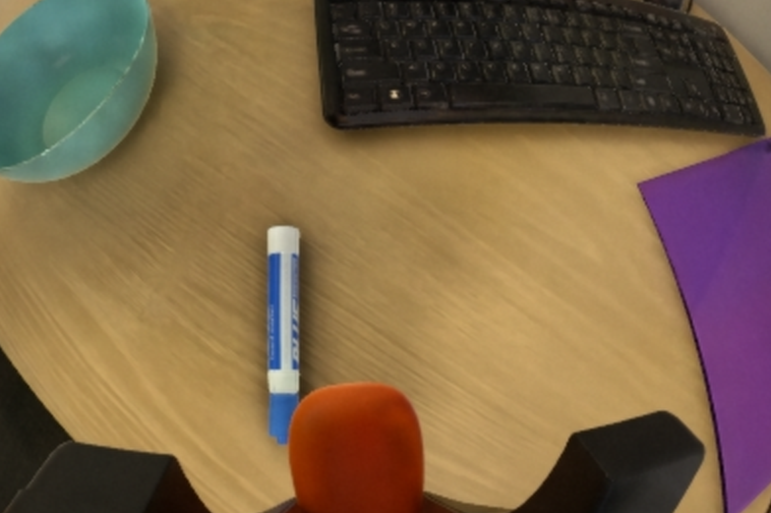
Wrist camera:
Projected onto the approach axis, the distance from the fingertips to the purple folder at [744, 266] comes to 110 millimetres.
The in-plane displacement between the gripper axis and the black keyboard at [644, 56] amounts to 252 millimetres to the right and 213 millimetres up.
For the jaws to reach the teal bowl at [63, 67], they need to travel 243 millimetres to the left, 202 millimetres up and 217 millimetres forward.
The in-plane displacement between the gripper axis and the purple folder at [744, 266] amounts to 327 millimetres to the right and 52 millimetres up.
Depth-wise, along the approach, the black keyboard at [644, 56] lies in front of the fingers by 191 millimetres.
